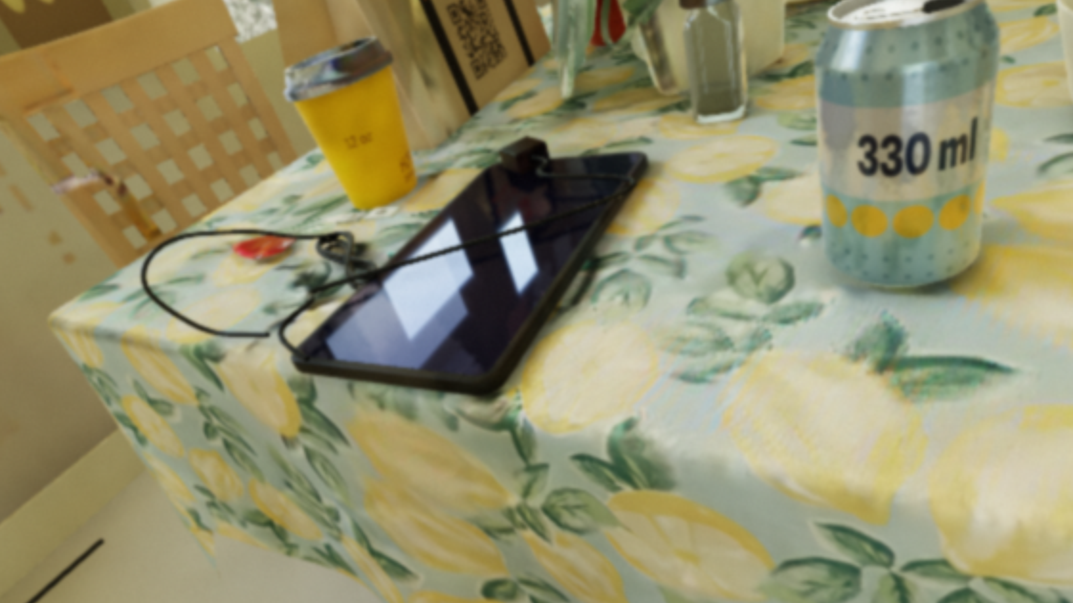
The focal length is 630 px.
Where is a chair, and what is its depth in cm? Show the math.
Location: (184, 33)
Opposite edges: (34, 168), (250, 66)
Size in pixels = sqrt((250 - 34)^2 + (168 - 66)^2) = 239 px
True size ≈ 37.3 cm
Depth = focal length * true size / size in pixels = 630 * 37.3 / 239 = 98.3 cm
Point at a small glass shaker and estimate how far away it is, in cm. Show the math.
Location: (714, 37)
Opposite edges: (709, 5), (723, 120)
Size in pixels = sqrt((723 - 709)^2 + (120 - 5)^2) = 116 px
True size ≈ 8.7 cm
Depth = focal length * true size / size in pixels = 630 * 8.7 / 116 = 47.2 cm
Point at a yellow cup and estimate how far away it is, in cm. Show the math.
Location: (372, 142)
Opposite edges: (329, 50), (385, 204)
Size in pixels = sqrt((385 - 329)^2 + (204 - 50)^2) = 164 px
True size ≈ 14.4 cm
Depth = focal length * true size / size in pixels = 630 * 14.4 / 164 = 55.3 cm
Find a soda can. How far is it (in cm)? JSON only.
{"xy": [938, 39], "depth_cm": 23.1}
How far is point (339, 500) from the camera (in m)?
0.444
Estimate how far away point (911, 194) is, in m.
0.261
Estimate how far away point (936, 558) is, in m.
0.217
